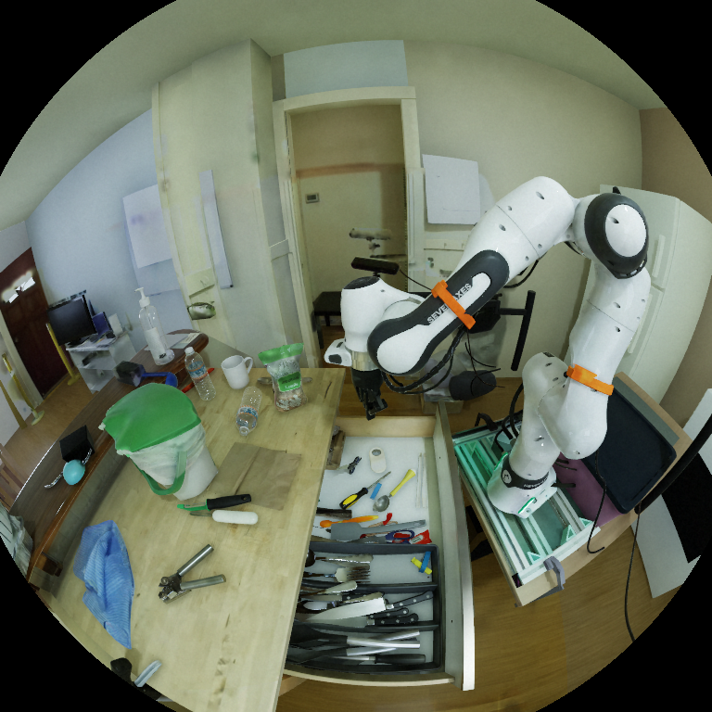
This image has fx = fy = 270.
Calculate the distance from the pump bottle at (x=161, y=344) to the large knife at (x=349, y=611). 92.7 cm.
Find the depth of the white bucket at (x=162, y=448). 42.3 cm.
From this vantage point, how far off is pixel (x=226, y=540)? 45.2 cm.
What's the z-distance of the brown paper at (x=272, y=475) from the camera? 60.2 cm.
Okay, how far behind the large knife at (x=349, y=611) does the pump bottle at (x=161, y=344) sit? 30.2 cm.
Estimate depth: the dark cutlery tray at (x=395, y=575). 52.1 cm.
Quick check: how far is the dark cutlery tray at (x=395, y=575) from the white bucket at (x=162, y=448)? 60.3 cm.
